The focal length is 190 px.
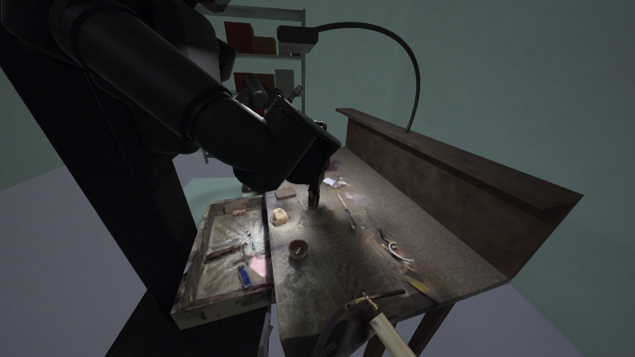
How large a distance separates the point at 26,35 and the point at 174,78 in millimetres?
184

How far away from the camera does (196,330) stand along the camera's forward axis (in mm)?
790

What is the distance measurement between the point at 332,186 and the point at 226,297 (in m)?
0.583

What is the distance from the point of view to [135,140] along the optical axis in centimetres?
43.9

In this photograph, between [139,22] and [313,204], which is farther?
[313,204]

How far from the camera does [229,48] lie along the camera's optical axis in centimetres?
61.6

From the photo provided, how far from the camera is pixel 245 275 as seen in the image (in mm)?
613

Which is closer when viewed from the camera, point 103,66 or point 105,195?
point 103,66

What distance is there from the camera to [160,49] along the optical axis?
212mm

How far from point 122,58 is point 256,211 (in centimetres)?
77.0

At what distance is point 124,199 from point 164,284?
38.0 centimetres

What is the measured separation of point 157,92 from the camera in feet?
0.666

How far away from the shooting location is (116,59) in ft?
0.659

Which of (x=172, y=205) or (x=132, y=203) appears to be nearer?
(x=132, y=203)

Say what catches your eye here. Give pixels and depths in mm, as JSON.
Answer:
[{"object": "shallow open drawer", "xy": [192, 304], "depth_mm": 481}]

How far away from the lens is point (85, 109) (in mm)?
413

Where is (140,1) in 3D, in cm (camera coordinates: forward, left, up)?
(24.6, 22.8, 22.8)

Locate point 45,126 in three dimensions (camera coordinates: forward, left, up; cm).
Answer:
(41.8, 59.4, 11.3)
